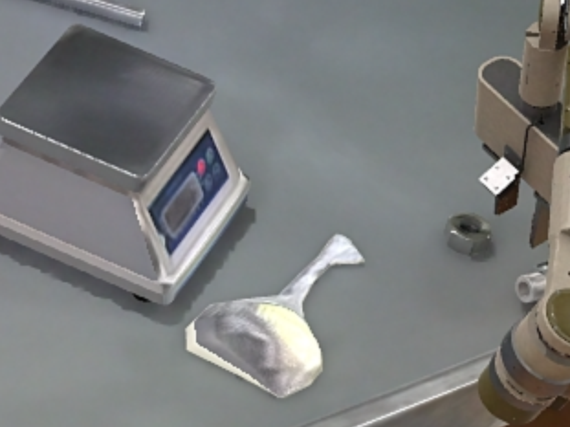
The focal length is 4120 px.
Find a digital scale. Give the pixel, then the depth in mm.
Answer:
[120, 138], 4192 mm

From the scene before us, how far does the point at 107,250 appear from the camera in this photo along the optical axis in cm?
419.9

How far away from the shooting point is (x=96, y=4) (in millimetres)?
4592

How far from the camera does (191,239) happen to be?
425.4 cm

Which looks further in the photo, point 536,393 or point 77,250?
point 77,250

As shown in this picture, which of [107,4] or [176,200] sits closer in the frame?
[176,200]

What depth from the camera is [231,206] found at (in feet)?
14.188

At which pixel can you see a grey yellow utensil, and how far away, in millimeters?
(277, 325), 4205 millimeters

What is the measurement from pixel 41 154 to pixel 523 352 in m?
0.667

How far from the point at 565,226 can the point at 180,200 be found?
1.937 feet

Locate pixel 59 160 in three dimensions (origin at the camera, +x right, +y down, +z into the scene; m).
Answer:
(-0.228, -0.054, 4.176)

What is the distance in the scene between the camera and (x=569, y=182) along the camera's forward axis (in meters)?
3.810

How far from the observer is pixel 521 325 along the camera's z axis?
375.9 centimetres

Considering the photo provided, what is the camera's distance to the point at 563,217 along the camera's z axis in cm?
378.7

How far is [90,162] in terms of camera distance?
416.1cm

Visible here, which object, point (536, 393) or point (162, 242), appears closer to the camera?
point (536, 393)

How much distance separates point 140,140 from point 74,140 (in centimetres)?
7.0

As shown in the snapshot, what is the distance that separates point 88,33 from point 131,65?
6.2 centimetres

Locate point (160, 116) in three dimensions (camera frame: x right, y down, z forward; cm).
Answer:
(-12.8, -10.0, 423.6)
